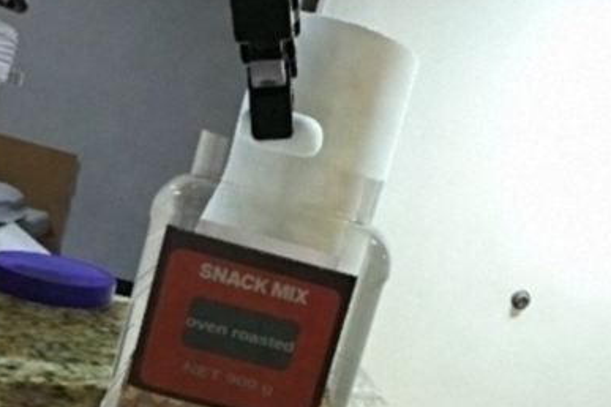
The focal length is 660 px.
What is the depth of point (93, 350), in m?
0.476
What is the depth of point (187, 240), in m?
0.314
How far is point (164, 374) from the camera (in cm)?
32.2
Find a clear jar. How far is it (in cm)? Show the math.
Position in the image: (228, 232)
Edge pixels: (134, 284), (366, 343)
Size in the image = sqrt((366 - 134)^2 + (343 - 284)^2) = 239 px
Actual size ≈ 11.9 cm
Distance = focal length * actual size / size in the image = 660 * 11.9 / 239 = 32.9 cm
